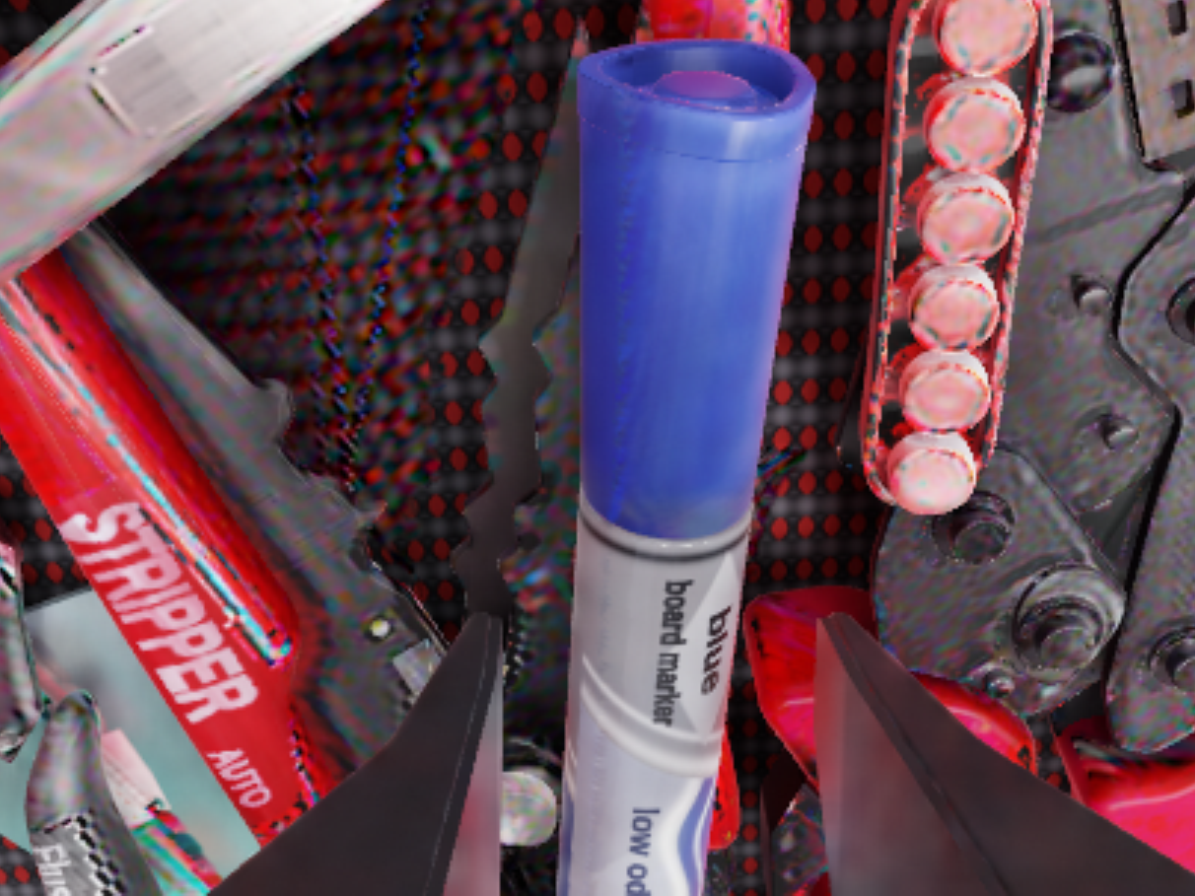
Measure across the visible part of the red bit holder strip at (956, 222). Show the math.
True size ≈ 1.2 cm
Opposite edges: (878, 214), (1023, 230)
Apparent size = √((1023 - 878)² + (230 - 214)²) = 146 px
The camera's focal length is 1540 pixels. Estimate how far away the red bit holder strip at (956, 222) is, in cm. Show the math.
Distance = focal length · true size / apparent size = 1540 · 1.2 / 146 = 12.7 cm
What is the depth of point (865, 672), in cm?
12.5
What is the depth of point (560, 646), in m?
0.160
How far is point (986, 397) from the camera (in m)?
0.135
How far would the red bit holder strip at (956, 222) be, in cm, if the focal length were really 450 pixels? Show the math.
Distance = focal length · true size / apparent size = 450 · 1.2 / 146 = 3.7 cm
